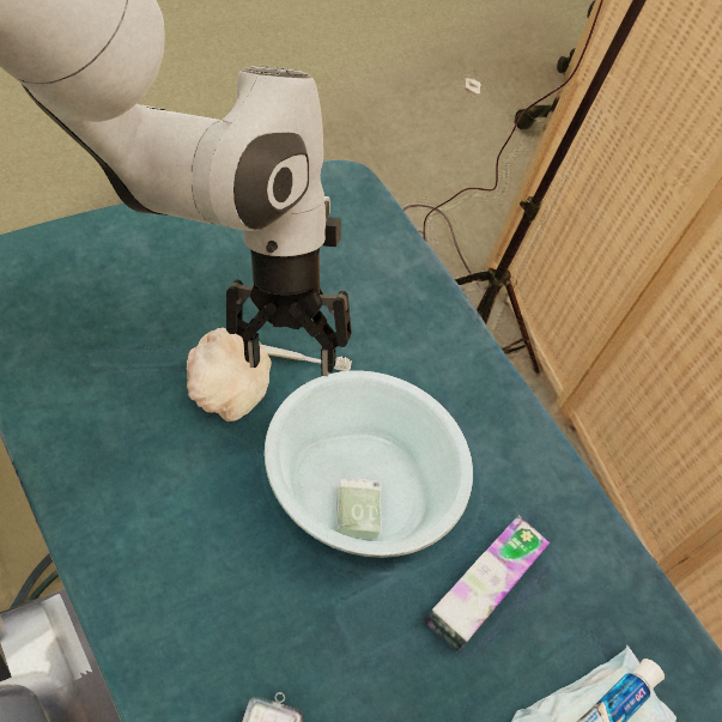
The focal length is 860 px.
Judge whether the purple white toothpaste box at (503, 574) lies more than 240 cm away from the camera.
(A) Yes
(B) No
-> (B) No
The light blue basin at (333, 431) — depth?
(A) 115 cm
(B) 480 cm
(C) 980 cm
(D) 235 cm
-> (A) 115 cm
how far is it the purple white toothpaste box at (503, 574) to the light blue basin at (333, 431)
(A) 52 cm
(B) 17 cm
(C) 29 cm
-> (C) 29 cm
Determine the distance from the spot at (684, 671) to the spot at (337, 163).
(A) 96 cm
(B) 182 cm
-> (A) 96 cm
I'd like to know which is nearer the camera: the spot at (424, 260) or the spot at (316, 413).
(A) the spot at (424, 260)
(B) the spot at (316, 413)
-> (B) the spot at (316, 413)
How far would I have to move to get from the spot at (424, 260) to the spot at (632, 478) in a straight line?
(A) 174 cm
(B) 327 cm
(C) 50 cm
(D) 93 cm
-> (D) 93 cm
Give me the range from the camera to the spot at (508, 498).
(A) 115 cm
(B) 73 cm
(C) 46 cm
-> (A) 115 cm
